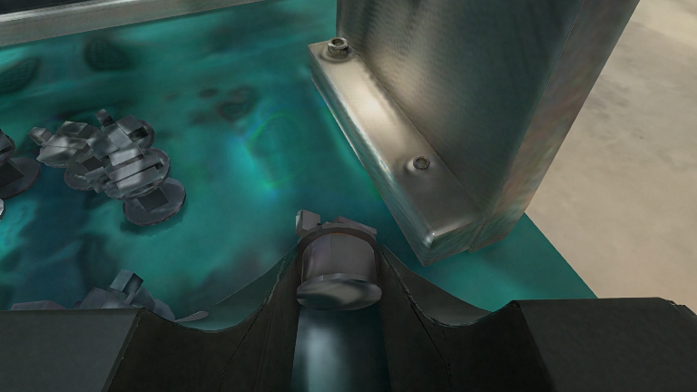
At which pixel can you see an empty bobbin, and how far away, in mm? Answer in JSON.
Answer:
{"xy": [140, 194], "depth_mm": 151}

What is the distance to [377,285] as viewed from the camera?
0.126 m

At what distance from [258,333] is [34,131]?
0.169m

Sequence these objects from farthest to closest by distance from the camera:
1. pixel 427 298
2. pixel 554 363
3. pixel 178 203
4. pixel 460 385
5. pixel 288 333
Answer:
1. pixel 178 203
2. pixel 288 333
3. pixel 427 298
4. pixel 460 385
5. pixel 554 363

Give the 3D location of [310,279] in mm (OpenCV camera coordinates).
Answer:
(-13, 29, 122)

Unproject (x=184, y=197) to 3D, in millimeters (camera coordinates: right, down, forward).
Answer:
(-84, 1, 176)

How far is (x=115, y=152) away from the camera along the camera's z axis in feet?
0.516

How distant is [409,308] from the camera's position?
0.085 meters

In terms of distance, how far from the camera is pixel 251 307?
3.29 inches

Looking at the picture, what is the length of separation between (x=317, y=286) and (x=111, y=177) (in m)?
0.106

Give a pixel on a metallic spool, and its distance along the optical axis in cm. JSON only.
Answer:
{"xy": [341, 287], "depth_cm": 12.4}

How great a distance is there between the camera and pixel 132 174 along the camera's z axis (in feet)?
0.504

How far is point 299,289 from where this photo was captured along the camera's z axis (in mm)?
126

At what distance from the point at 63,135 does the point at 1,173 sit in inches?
1.57

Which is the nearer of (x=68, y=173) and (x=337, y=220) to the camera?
(x=337, y=220)

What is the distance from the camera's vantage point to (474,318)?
6.8cm

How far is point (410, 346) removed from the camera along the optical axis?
8.6 cm

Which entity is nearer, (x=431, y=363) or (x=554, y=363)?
(x=554, y=363)
